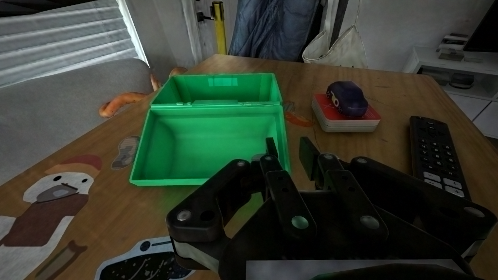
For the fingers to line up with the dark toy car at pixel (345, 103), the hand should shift 3.4 in right.
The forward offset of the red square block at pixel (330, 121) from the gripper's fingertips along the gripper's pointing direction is 3.0 in.
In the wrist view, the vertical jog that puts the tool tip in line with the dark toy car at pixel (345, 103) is 0.8 in up.
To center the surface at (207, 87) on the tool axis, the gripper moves 3.6 in left and 1.4 in up.
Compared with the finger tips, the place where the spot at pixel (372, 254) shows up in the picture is lower.
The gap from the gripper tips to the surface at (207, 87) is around 6.0 in.
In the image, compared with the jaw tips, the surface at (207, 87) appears higher.
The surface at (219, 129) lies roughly 3.3 in from the fingertips.
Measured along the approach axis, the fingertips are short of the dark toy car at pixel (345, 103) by 3.2 in.
